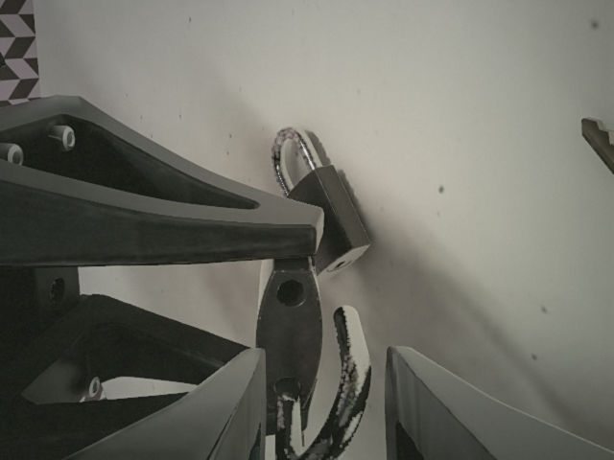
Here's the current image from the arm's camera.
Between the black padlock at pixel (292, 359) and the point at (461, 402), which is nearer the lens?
point at (461, 402)

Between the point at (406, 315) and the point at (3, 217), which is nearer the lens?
point at (3, 217)

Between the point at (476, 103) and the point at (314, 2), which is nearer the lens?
point at (476, 103)

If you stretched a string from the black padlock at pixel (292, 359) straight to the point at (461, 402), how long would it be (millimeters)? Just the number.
54

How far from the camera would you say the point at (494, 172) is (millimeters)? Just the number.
142

